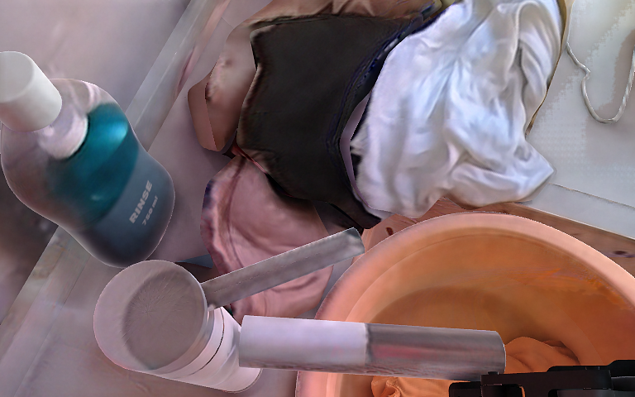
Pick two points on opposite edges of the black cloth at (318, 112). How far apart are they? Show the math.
True span ≈ 16.0 cm
Opposite edges: (306, 199), (333, 17)
Span in pixels = √((333 − 306)² + (199 − 17)²) = 184 px
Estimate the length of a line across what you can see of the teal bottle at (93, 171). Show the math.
True span ≈ 8.7 cm
Opposite edges: (43, 216), (136, 135)
Span in pixels = √((136 − 43)² + (216 − 135)²) = 123 px
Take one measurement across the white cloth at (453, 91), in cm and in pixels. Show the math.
True span ≈ 18.6 cm
Opposite edges: (453, 2), (453, 203)
Span in pixels = 203 − 2 = 201 px
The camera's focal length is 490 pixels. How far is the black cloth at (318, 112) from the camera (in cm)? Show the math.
Depth = focal length × true span ÷ span in pixels = 490 × 16.0 ÷ 184 = 42.6 cm
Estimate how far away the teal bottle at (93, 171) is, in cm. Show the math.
Depth = focal length × true span ÷ span in pixels = 490 × 8.7 ÷ 123 = 34.7 cm
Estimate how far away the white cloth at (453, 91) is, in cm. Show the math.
Depth = focal length × true span ÷ span in pixels = 490 × 18.6 ÷ 201 = 45.3 cm
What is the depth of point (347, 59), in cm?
42.5
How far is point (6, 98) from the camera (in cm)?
24.9
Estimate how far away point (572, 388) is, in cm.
20.1
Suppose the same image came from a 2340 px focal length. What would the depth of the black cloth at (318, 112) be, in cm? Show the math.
Depth = focal length × true span ÷ span in pixels = 2340 × 16.0 ÷ 184 = 203.5 cm
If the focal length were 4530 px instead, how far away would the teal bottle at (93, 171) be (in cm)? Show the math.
Depth = focal length × true span ÷ span in pixels = 4530 × 8.7 ÷ 123 = 320.4 cm
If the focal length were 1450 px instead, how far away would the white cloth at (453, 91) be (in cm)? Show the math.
Depth = focal length × true span ÷ span in pixels = 1450 × 18.6 ÷ 201 = 134.2 cm
